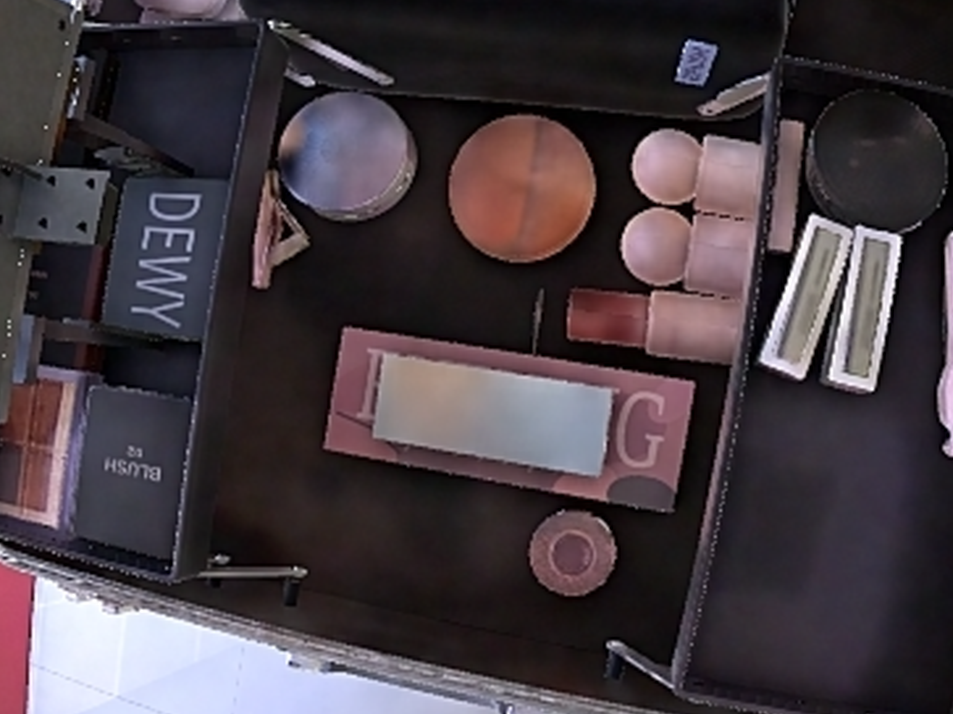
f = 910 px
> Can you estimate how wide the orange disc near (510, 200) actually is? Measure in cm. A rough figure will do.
8 centimetres wide.
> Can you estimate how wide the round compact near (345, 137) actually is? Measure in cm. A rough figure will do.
8 centimetres wide.
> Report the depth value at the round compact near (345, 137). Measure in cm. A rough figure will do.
About 48 centimetres.
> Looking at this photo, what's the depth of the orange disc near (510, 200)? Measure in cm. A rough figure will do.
Looks like 46 centimetres.
